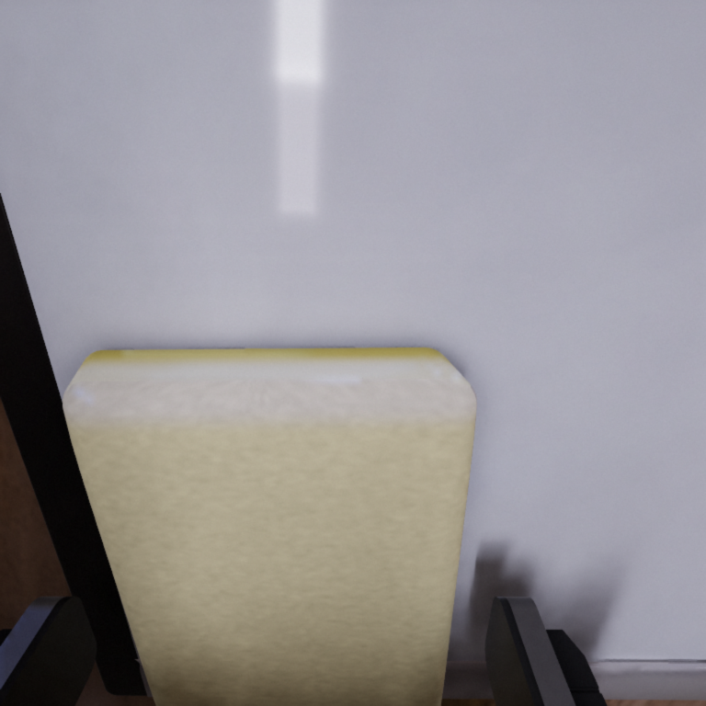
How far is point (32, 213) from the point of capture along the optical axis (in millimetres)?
80

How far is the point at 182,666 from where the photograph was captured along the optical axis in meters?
0.104

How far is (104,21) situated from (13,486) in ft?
0.370

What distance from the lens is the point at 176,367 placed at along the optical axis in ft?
0.269

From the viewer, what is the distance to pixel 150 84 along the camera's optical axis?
0.072 metres

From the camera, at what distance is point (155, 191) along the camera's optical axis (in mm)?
78

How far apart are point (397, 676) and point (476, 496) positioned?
0.045 m

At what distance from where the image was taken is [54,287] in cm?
8.5

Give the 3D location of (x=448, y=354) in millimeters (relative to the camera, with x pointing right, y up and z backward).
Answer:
(19, 0, -91)

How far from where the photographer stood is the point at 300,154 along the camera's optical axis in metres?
0.076

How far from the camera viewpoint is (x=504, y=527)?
0.364 ft

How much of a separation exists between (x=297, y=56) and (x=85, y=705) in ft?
0.698

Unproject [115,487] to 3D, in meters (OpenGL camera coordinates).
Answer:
(-0.043, -0.024, -0.082)

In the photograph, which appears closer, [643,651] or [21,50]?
[21,50]

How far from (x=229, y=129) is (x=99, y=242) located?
31mm

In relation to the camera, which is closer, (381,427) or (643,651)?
(381,427)
